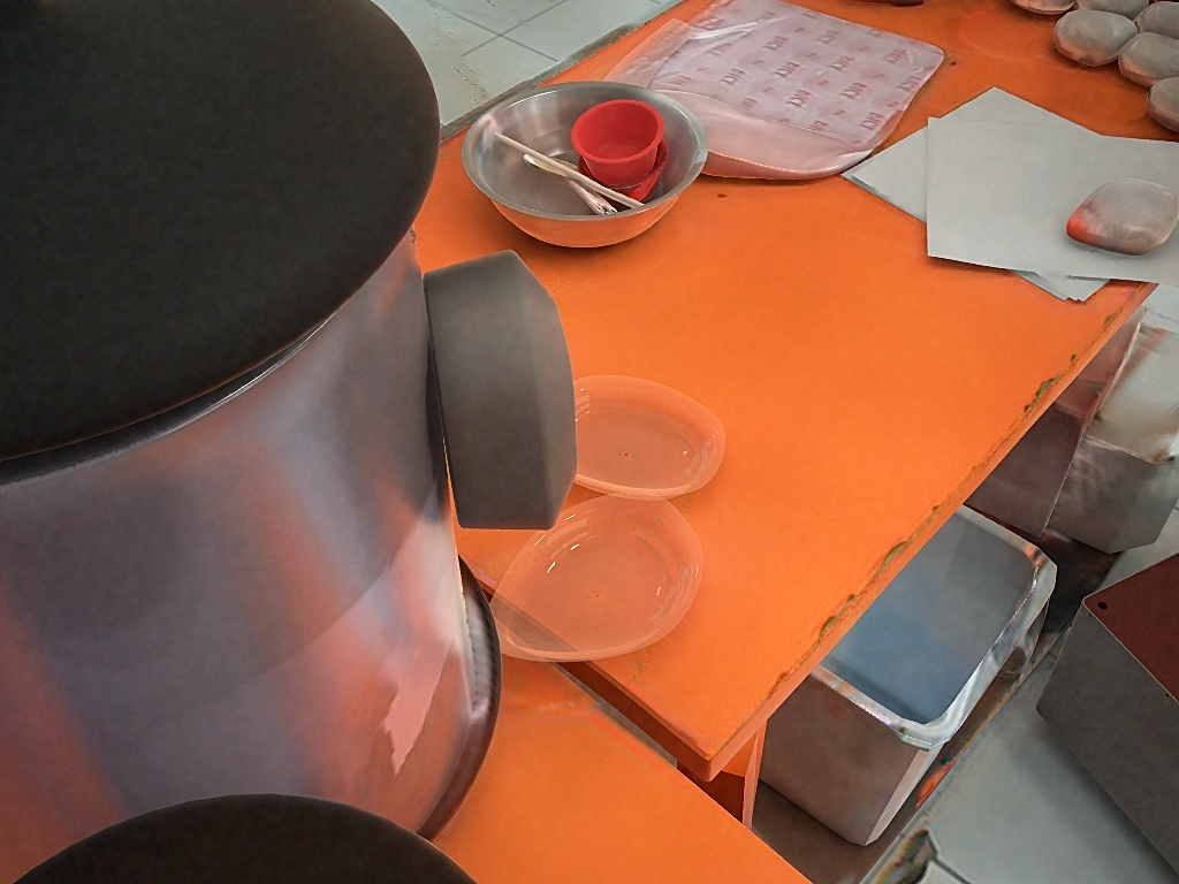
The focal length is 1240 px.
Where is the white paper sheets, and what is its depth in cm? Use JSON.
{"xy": [982, 206], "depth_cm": 122.6}
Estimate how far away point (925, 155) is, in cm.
129.1
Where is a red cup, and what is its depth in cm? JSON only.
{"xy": [624, 124], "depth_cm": 125.1}
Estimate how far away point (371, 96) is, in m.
0.498
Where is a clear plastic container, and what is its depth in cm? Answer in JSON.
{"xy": [658, 588], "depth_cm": 91.7}
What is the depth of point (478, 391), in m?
0.602
